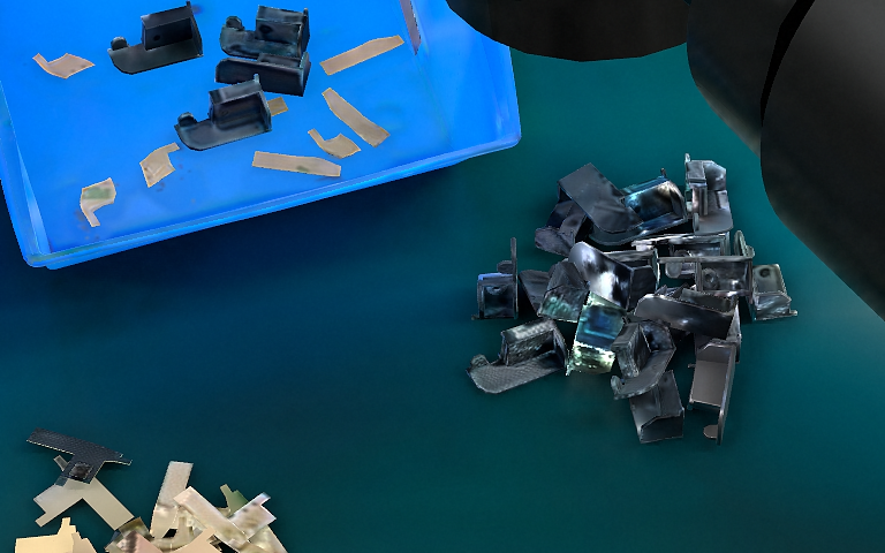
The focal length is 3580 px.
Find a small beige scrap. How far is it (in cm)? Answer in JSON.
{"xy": [341, 145], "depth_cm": 88.0}
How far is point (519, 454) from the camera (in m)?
0.832
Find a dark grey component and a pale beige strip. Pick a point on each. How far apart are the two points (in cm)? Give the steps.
Dark grey component: pixel (242, 104), depth ≈ 88.0 cm
Pale beige strip: pixel (195, 502), depth ≈ 81.7 cm
Offset across the image ≈ 9.4 cm
Depth offset = 88.0 − 81.7 = 6.3 cm
Total distance = √(offset across the image² + depth offset²) = √(9.4² + 6.3²) = 11.3 cm
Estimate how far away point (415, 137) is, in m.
0.884
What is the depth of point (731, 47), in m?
0.532
